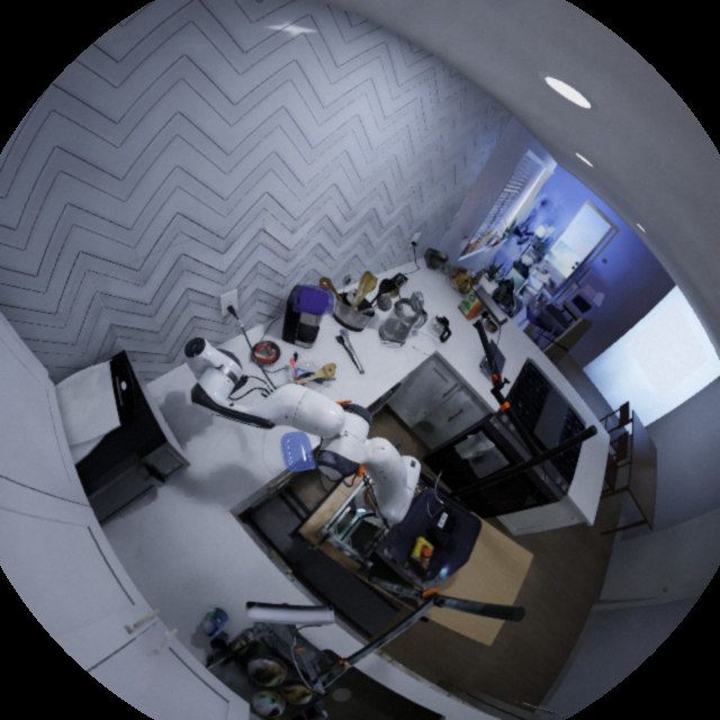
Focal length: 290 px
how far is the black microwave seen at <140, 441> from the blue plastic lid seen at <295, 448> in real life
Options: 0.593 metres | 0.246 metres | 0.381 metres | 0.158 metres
0.593 metres

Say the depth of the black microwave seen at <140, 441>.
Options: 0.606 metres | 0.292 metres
0.606 metres

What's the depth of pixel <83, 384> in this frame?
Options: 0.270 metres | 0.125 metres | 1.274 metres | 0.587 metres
0.587 metres

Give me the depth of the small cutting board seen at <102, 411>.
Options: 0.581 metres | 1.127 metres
0.581 metres

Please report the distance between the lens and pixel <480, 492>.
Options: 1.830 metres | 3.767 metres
1.830 metres

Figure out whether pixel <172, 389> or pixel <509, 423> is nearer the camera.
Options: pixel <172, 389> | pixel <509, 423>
pixel <172, 389>

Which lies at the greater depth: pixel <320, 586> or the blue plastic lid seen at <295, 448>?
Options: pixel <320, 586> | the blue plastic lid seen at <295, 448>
pixel <320, 586>

